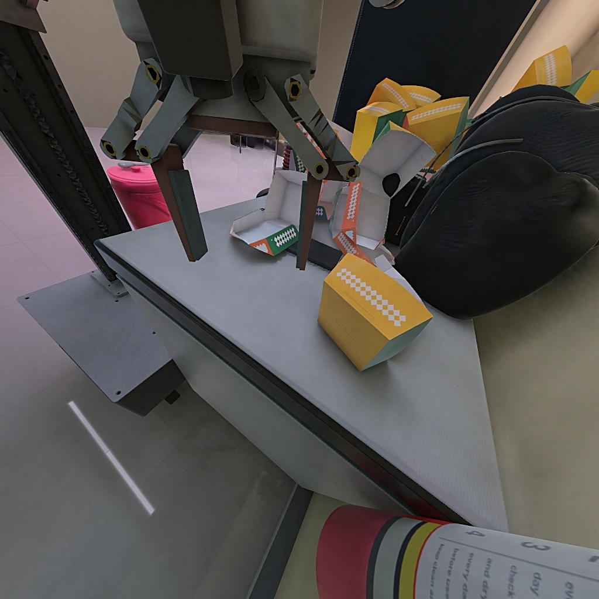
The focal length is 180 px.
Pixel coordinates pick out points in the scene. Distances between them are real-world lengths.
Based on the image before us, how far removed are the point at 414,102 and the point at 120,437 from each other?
4.706 feet

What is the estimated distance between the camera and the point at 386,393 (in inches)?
8.49

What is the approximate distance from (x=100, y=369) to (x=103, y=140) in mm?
716

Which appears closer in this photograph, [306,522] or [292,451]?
[292,451]

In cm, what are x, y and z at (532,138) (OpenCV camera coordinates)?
(30.1, -20.8, 23.6)

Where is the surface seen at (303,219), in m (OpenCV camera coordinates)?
(0.003, -0.055, 0.125)

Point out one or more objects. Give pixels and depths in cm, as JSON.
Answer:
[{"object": "half folded cardboard box", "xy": [392, 309], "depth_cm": 16.8}, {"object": "takeaway box", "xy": [367, 226], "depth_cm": 40.5}]

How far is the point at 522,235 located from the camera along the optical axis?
250 millimetres

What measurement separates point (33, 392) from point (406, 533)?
136.3 centimetres

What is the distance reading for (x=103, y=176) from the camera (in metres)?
0.529

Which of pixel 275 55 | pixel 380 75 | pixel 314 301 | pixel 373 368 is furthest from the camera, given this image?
pixel 380 75

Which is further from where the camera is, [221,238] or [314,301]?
[221,238]

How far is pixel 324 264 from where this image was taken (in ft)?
1.149

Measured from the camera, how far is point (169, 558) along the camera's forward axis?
574 millimetres

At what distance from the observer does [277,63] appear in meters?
0.083

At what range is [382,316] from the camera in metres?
0.167

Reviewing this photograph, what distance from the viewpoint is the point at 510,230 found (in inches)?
9.96

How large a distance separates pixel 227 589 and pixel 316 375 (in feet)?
2.984
